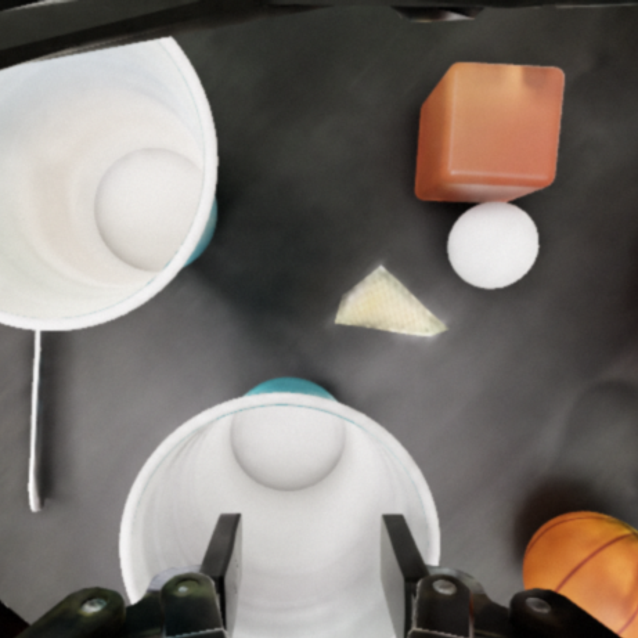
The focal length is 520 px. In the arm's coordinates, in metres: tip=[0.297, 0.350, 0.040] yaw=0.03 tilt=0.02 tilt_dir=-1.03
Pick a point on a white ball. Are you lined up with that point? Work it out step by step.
White ball: pixel (489, 231)
Where the gripper would land: (306, 435)
Offset right in the image ≈ 0.078 m
Offset up in the image ≈ 0.101 m
Image right, in the arm's axes = (cos(yaw), sin(yaw)) = (cos(0.03), sin(0.03)) = (1.000, 0.030)
Image up, in the arm's axes = (-sin(yaw), cos(yaw)) = (-0.030, 1.000)
Move = offset right × image right + offset up × image up = 0.078 × (1.000, 0.030) + 0.101 × (-0.030, 1.000) = (0.075, 0.103) m
New position = tip + move = (0.297, 0.350) + (0.075, 0.103) = (0.372, 0.453) m
Distance to move = √(0.075² + 0.103²) = 0.127 m
Lined up (within 0.02 m)? 0.127 ≥ 0.02, so no
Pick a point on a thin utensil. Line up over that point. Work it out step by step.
Thin utensil: pixel (35, 501)
Where the gripper would land: (306, 435)
Offset right in the image ≈ -0.135 m
Offset up in the image ≈ -0.028 m
Image right, in the arm's axes = (cos(yaw), sin(yaw)) = (cos(0.03), sin(0.03)) = (1.000, 0.030)
Image up, in the arm's axes = (-sin(yaw), cos(yaw)) = (-0.030, 1.000)
Move = offset right × image right + offset up × image up = -0.135 × (1.000, 0.030) + (-0.028) × (-0.030, 1.000) = (-0.134, -0.032) m
New position = tip + move = (0.297, 0.350) + (-0.134, -0.032) = (0.163, 0.318) m
Distance to move = √((-0.134)² + (-0.032)²) = 0.138 m
Already lined up (within 0.02 m)? 0.138 ≥ 0.02, so no
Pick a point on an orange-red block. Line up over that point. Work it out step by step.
Orange-red block: pixel (503, 110)
Where the gripper would land: (306, 435)
Offset right in the image ≈ 0.077 m
Offset up in the image ≈ 0.148 m
Image right, in the arm's axes = (cos(yaw), sin(yaw)) = (cos(0.03), sin(0.03)) = (1.000, 0.030)
Image up, in the arm's axes = (-sin(yaw), cos(yaw)) = (-0.030, 1.000)
Move = offset right × image right + offset up × image up = 0.077 × (1.000, 0.030) + 0.148 × (-0.030, 1.000) = (0.073, 0.150) m
New position = tip + move = (0.297, 0.350) + (0.073, 0.150) = (0.370, 0.500) m
Distance to move = √(0.073² + 0.150²) = 0.167 m
Already lined up (within 0.02 m)? 0.167 ≥ 0.02, so no
